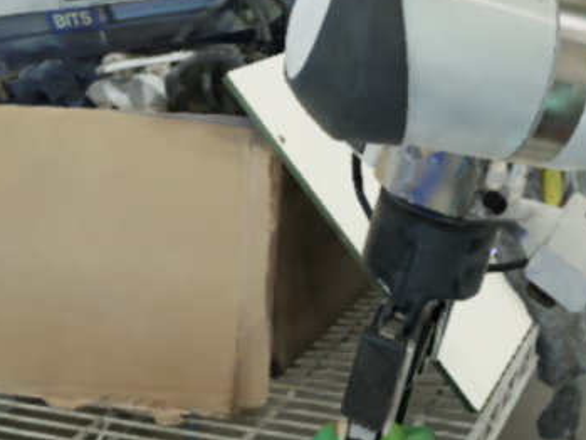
What's the camera depth reading for the spot at pixel (x=491, y=267)? 78.9cm
What's the camera depth reading for the spot at pixel (x=408, y=335)? 70.6cm
What's the camera depth reading for the spot at pixel (x=197, y=251)? 87.1cm
What's the camera depth reading for the spot at pixel (x=583, y=39)? 56.0cm
